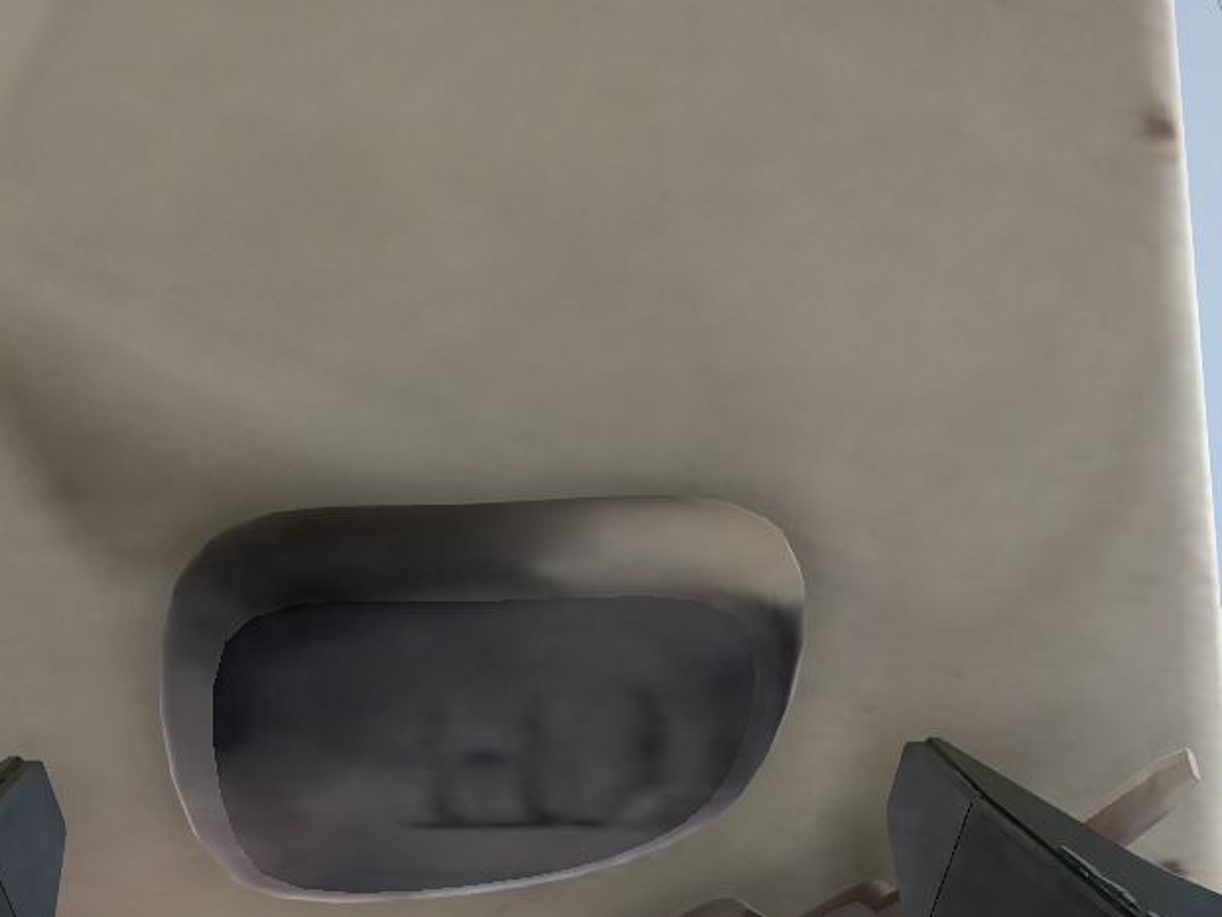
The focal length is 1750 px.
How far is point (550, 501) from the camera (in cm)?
15.0
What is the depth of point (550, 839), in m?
0.163
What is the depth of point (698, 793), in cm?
15.9
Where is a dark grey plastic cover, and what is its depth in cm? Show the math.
Pixel: (424, 768)
Edge pixels: (160, 711), (796, 687)
Apparent size = √((796 − 160)² + (711 − 687)²) = 636 px
Actual size ≈ 5.6 cm
Distance from the camera = focal length × actual size ÷ apparent size = 1750 × 5.6 ÷ 636 = 15.4 cm
